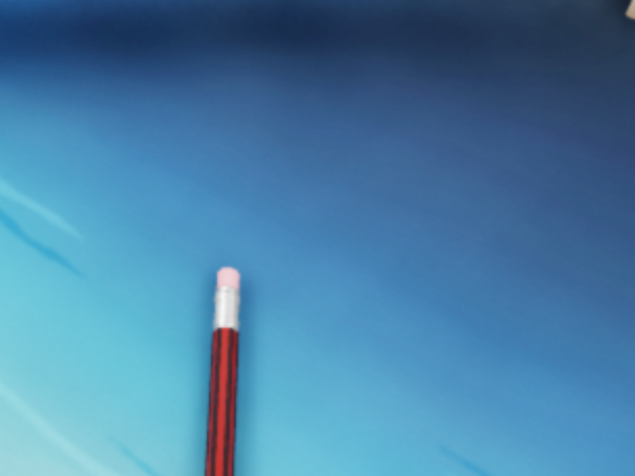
From where this photo was taken, how far away is the point at 425,65? Report lengths in millimeters.
=> Its depth is about 295 mm.
camera-to-point at 65,172 minus camera-to-point at 205,464? Report lengths in millimeters.
=> It's 54 mm farther away.
Need depth of the point at 13,381 from the camera. Report lengths in millimeters.
=> About 209 mm.
Is the point at 74,115 further back in the scene than the point at 539,399?
=> yep
what is distance of the point at 383,389 to the camera
Report lengths in millimeters.
=> Estimated at 220 mm.
Estimate the real-world distance between the point at 539,399 and the point at 383,389. Report lengths in millimeters.
=> Around 48 mm, point to point.
How distant is the point at 205,464 from the point at 74,115? Report lengths in millimeters.
=> It comes to 146 mm.
What's the straight distance from the point at 425,65 over to the point at 13,381? Report lengths in millimeters.
=> I get 199 mm.
